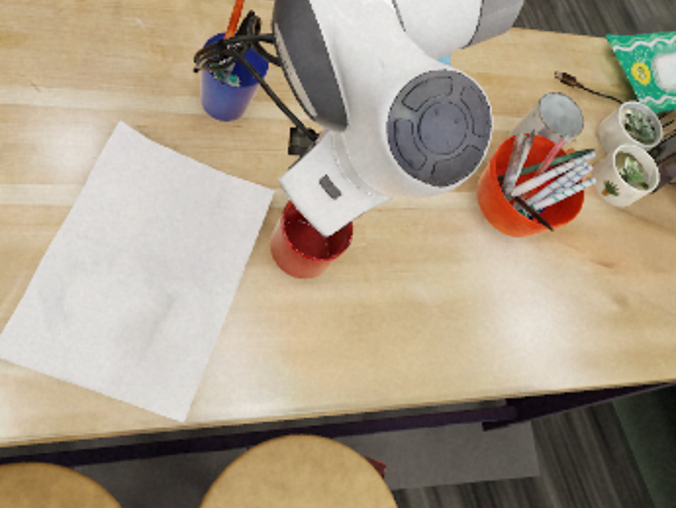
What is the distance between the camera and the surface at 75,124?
roughly 32.3 in
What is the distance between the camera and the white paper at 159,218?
roughly 31.7 in
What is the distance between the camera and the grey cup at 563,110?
roughly 38.2 in
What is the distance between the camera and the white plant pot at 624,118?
roughly 41.0 in
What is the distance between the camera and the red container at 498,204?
roughly 35.0 in
